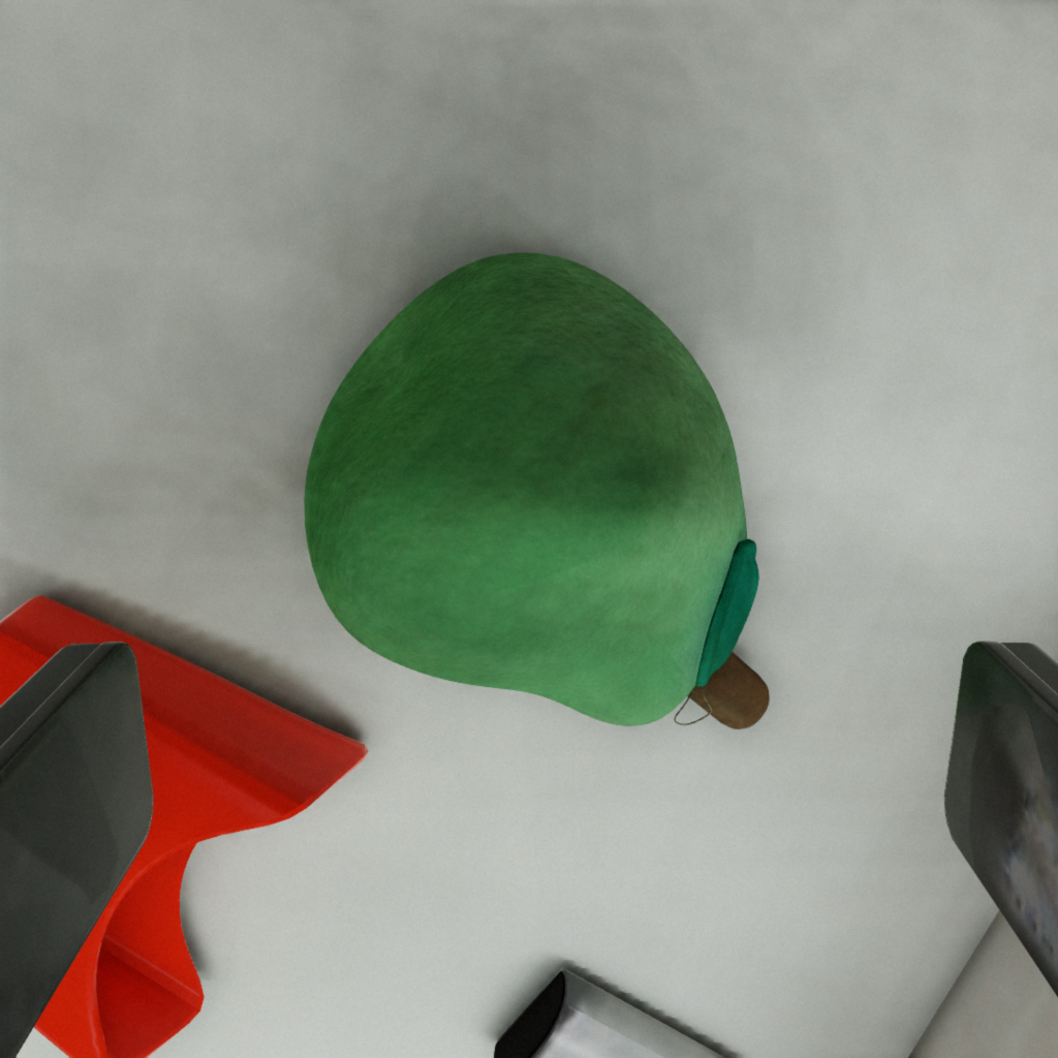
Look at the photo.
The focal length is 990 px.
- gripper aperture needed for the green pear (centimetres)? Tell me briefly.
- The span of the green pear from edge to edge is 6.1 centimeters.
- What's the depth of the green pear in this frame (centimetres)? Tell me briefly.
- The green pear is at a depth of 12.5 centimeters.
